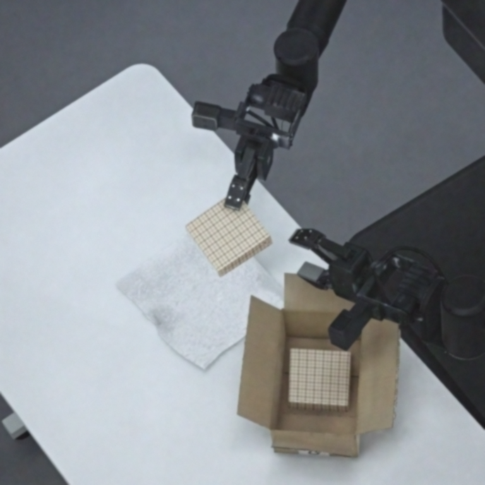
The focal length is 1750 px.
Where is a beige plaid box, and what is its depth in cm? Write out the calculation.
Position in the image: (227, 240)
Opposite edges: (202, 253), (255, 216)
Size in the image = sqrt((255 - 202)**2 + (253 - 216)**2) = 65 px
Physical size ~ 10.7 cm
Distance from the camera = focal length * physical size / size in the image = 1750 * 10.7 / 65 = 288.1 cm
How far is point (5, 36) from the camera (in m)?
4.379
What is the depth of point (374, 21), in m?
4.349
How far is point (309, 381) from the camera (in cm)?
291.9
